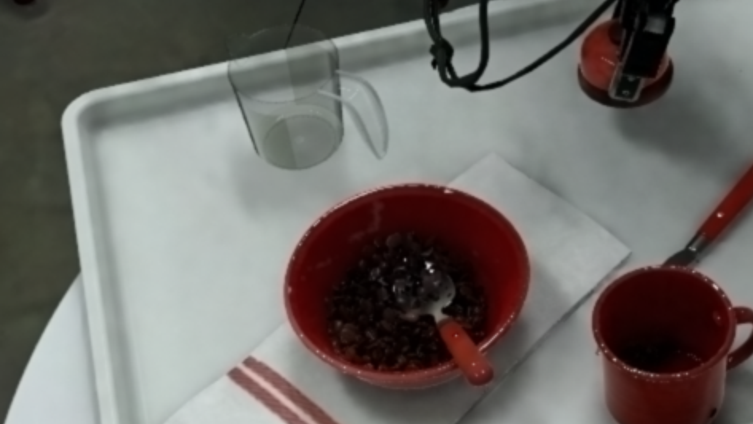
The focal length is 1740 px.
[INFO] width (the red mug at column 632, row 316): 0.10 m
